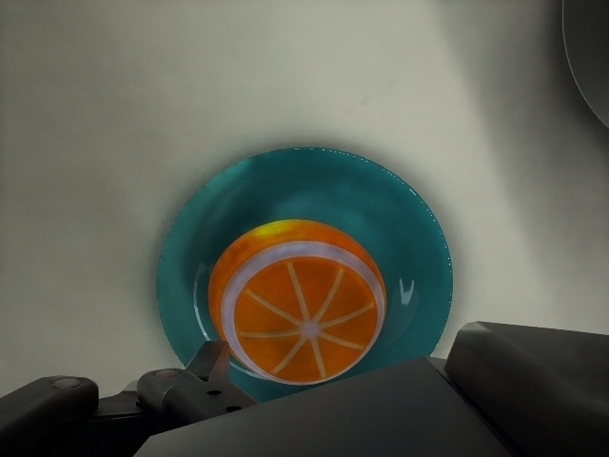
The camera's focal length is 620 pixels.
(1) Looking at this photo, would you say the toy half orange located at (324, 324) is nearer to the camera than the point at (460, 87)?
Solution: Yes
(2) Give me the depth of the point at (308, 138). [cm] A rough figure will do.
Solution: 22
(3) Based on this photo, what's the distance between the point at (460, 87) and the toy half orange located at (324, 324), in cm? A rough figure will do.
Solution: 10
